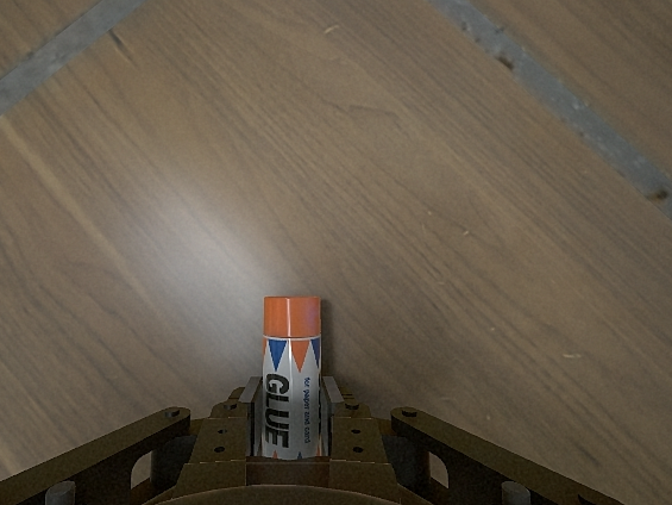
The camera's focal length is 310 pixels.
Input: Where along the depth axis is the surface at [526, 80], counting from the camera?
Options: 20cm | 36cm
Output: 20cm
Input: Need the closer of the glue stick located at [294, 348] and the surface at [332, 266] to the camera.
Options: the glue stick located at [294, 348] | the surface at [332, 266]
Output: the glue stick located at [294, 348]
Input: Is the camera closer to the surface at [330, 143] than to the surface at [567, 20]?
Options: No | Yes
Output: Yes
